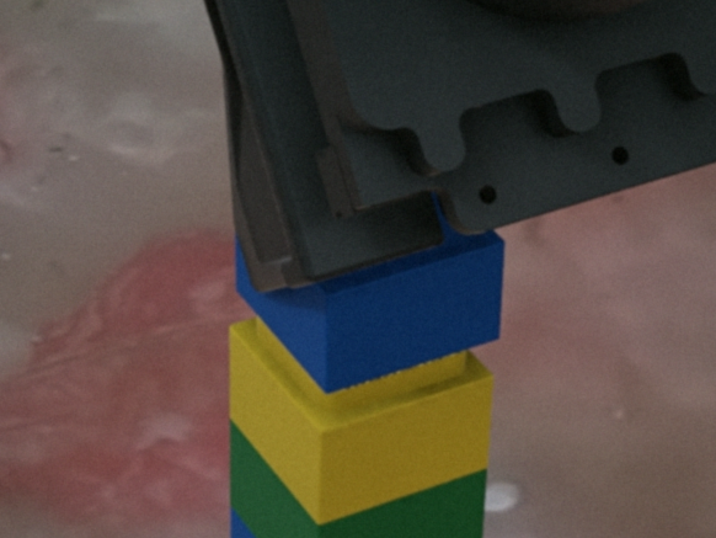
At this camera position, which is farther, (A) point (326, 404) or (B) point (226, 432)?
(B) point (226, 432)

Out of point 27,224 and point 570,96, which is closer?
point 570,96

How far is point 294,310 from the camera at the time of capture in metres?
0.427

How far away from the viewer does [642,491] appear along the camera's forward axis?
56.5cm

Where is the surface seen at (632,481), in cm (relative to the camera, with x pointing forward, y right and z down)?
(56.8, 5.7, 4.4)

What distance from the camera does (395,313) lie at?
0.423 m

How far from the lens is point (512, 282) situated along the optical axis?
62.5 cm

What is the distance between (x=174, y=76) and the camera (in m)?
0.695

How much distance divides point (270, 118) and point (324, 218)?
0.048ft

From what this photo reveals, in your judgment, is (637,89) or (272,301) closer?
(637,89)

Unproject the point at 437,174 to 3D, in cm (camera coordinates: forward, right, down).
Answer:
(34.3, 1.0, -1.2)

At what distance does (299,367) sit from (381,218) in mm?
78

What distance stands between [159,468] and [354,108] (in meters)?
0.245

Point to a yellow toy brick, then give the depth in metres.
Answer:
(369, 462), 0.434 metres

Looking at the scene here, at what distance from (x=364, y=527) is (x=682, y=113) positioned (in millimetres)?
112

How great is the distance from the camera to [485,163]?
0.346 m

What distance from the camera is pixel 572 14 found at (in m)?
0.340

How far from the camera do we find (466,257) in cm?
42.4
